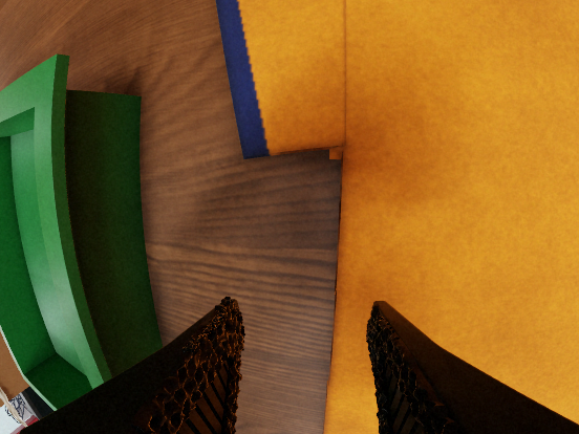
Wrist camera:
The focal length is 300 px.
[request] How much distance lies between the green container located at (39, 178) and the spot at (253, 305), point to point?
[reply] 142 mm
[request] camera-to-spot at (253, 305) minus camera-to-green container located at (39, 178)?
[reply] 64 mm
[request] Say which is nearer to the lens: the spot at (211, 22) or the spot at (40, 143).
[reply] the spot at (40, 143)
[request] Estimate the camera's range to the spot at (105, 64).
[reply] 172 mm
